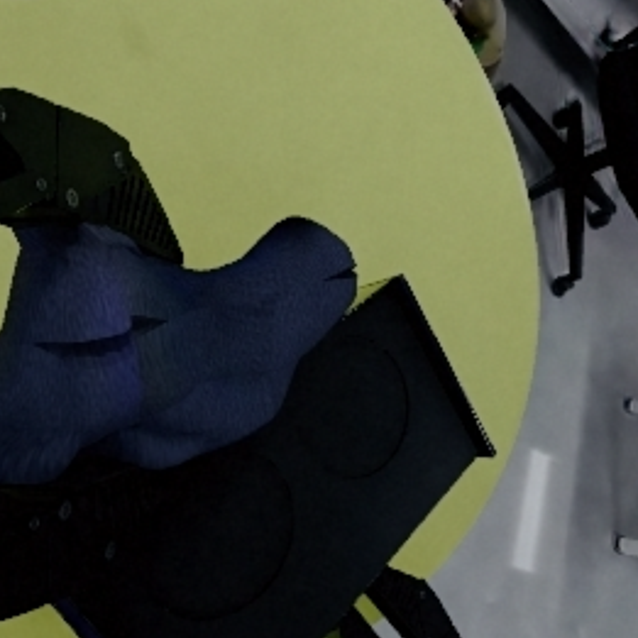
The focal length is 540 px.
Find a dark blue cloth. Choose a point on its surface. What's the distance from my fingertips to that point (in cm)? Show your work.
Where the fingertips would meet: at (154, 354), depth ≈ 20.8 cm
Dark blue cloth: at (182, 355), depth ≈ 17.3 cm
Forward = object depth - fingertip depth = 17.3 - 20.8 = -3.5 cm
Right of the fingertips ≈ 2.0 cm
Down from the fingertips ≈ 0.0 cm
Distance = √(forward² + right² + down²) = √((-3.5)² + 2.0² + 0.0²) = 4.0 cm
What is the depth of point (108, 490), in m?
0.15
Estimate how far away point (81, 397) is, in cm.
14.4
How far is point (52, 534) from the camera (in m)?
0.13
